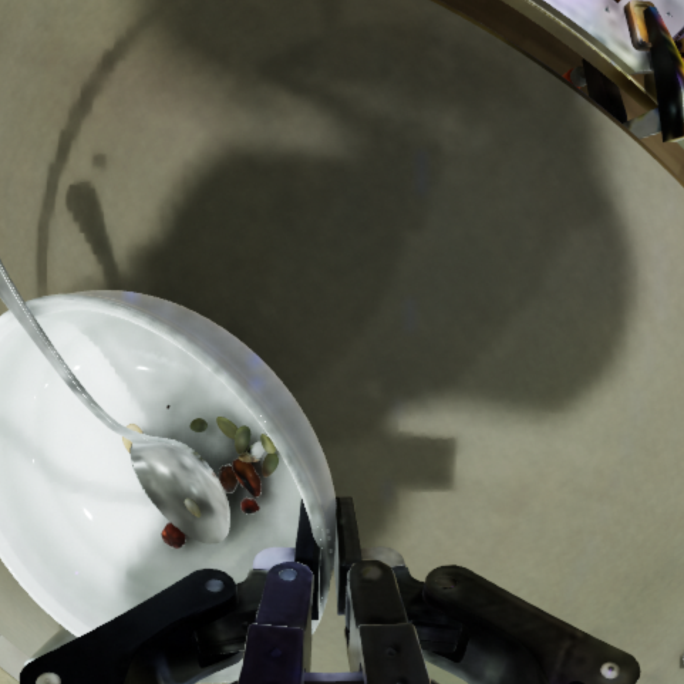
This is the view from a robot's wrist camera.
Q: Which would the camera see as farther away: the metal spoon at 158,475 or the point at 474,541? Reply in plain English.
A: The more distant is the point at 474,541.
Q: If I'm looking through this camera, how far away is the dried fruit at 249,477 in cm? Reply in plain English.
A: Roughly 17.2 centimeters.
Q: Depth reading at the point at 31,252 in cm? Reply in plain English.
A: 21.4 centimeters from the camera.
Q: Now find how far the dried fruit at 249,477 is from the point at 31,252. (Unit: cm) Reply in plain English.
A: It comes to 18.3 centimeters.
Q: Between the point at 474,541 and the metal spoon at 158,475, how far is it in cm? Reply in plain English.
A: It comes to 16.8 centimeters.
